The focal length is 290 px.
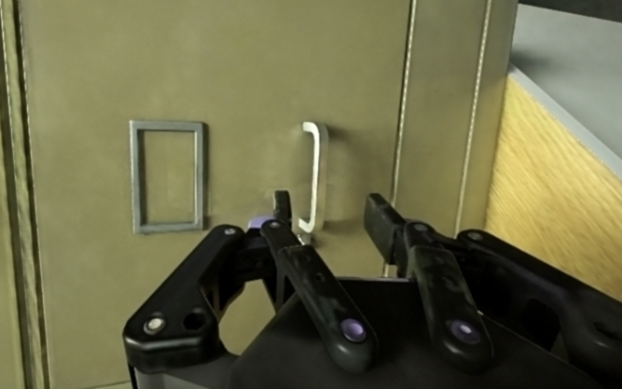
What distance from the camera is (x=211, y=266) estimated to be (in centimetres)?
9.4

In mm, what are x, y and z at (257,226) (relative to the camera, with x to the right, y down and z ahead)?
(-26, 13, 131)

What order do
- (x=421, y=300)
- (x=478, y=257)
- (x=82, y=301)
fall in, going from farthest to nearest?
(x=82, y=301), (x=478, y=257), (x=421, y=300)

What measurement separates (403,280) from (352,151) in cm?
18.9

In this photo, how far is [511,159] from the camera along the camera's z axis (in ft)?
1.126

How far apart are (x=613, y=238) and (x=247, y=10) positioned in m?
0.339

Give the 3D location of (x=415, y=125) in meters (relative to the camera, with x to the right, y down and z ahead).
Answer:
(0.094, -0.070, 0.302)

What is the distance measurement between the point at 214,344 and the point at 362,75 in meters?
0.250

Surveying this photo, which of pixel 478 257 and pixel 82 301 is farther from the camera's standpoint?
pixel 82 301

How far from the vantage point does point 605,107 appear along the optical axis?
426mm

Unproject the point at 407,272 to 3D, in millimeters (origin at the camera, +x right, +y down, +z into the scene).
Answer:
(32, 27, 117)

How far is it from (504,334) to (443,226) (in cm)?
27.5

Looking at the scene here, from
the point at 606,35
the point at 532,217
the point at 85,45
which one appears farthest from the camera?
the point at 606,35

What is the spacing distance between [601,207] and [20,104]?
447 mm

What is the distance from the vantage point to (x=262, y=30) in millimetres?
219

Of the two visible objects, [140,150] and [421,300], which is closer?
[421,300]

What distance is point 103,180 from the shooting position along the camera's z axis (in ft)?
0.638

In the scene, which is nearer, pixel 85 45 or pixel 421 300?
pixel 421 300

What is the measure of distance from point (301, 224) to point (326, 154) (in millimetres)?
70

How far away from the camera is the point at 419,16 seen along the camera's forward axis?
27.5 cm

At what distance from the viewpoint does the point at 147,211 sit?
21.4cm

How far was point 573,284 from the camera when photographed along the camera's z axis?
0.107 m

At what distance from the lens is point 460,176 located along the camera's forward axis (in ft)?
1.128
